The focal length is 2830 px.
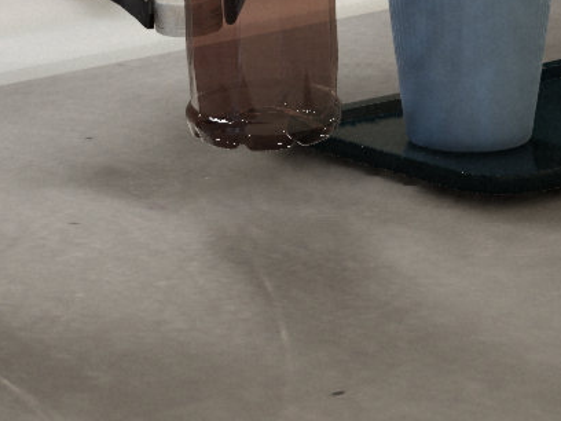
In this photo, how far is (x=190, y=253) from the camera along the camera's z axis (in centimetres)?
112.8

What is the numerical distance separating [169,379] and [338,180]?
0.878 ft

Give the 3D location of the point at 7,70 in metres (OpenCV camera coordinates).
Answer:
(-0.140, -0.072, 1.451)

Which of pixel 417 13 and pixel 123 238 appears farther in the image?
pixel 417 13

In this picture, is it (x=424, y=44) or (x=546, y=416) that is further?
(x=424, y=44)

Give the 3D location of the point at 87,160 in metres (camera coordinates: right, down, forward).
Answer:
(-0.087, -0.023, 1.279)

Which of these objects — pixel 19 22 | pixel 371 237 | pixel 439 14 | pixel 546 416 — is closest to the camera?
pixel 546 416

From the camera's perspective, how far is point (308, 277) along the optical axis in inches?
42.97

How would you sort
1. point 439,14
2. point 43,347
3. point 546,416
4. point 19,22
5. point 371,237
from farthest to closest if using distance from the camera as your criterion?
1. point 19,22
2. point 439,14
3. point 371,237
4. point 43,347
5. point 546,416

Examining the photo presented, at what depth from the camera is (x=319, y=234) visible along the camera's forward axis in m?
1.15

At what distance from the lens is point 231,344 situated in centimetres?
101.4

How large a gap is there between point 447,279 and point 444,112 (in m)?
0.17

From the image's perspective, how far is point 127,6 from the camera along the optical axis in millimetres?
1257

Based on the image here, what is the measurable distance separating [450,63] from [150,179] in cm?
14.1

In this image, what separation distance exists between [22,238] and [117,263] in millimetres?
58

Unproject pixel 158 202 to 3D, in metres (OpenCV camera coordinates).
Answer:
(-0.052, -0.003, 1.204)

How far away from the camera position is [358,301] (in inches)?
41.67

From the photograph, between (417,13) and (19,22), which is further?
(19,22)

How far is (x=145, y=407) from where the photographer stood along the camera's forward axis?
951 mm

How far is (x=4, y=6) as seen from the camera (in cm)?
160.0

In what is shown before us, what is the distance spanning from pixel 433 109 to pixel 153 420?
1.112 feet

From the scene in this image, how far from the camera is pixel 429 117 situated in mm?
1242

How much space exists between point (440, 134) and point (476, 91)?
26 mm
